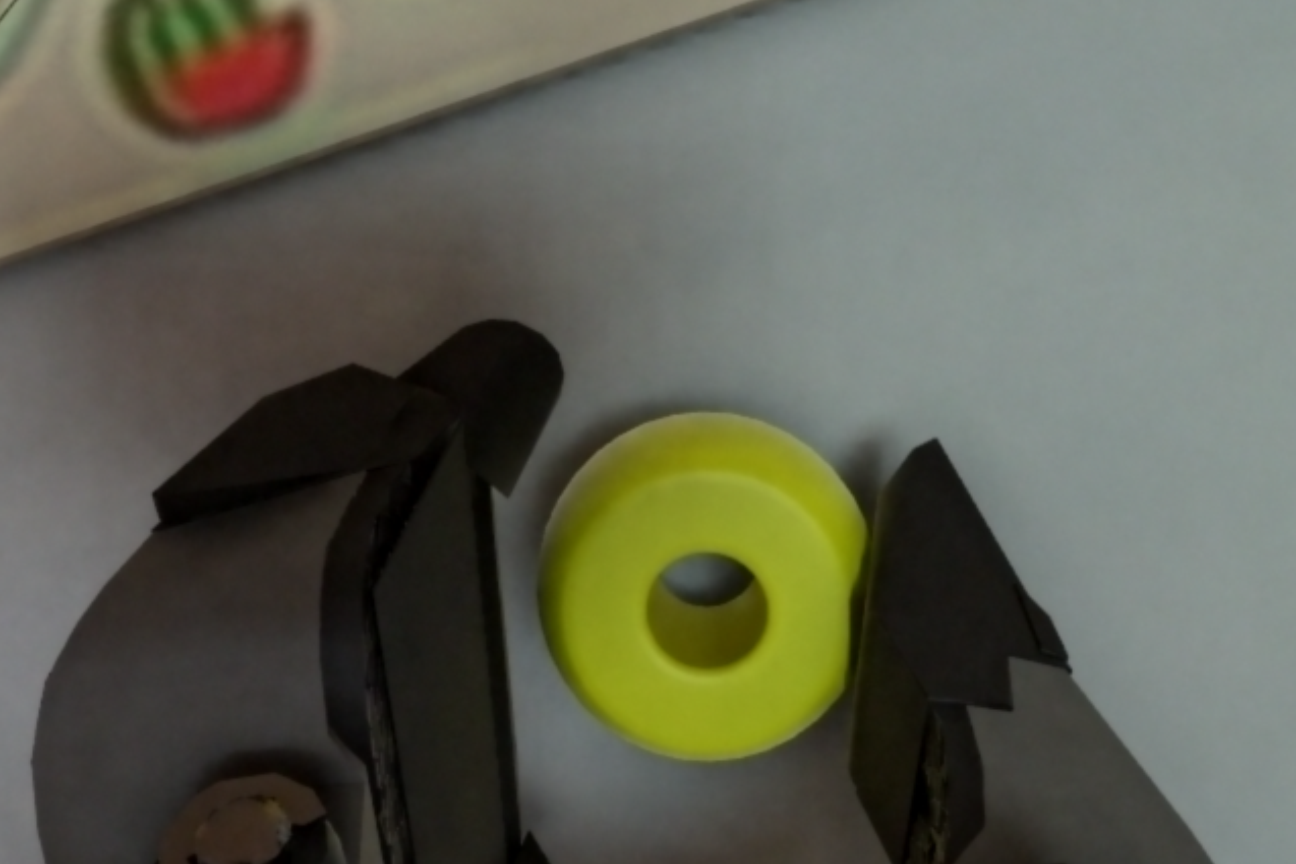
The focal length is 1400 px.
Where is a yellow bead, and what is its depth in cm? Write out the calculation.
Position in the image: (700, 712)
Opposite edges: (680, 758), (721, 412)
Span in pixels = √((721 − 680)² + (758 − 412)²) = 348 px
Real span ≈ 2.9 cm
Depth = focal length × real span ÷ span in pixels = 1400 × 2.9 ÷ 348 = 11.7 cm
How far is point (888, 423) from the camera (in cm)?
14.3
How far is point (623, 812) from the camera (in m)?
0.15
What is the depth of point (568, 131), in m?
0.14
